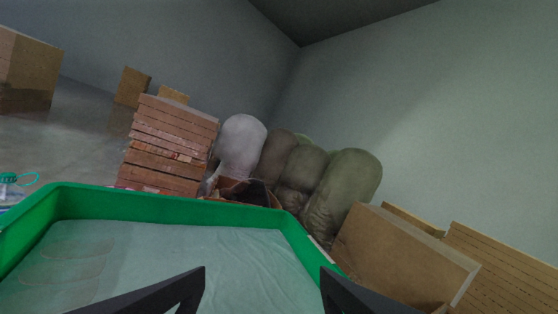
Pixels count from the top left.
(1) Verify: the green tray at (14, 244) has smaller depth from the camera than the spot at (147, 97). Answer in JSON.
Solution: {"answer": true}
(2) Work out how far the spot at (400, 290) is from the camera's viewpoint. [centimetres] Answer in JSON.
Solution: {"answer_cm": 102.4}
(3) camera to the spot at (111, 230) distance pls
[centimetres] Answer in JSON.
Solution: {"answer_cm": 33.6}
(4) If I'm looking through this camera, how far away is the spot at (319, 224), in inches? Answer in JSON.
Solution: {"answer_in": 67.9}
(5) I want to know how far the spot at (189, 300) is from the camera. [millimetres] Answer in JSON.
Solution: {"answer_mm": 87}
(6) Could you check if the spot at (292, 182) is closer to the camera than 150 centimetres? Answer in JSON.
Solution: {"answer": false}
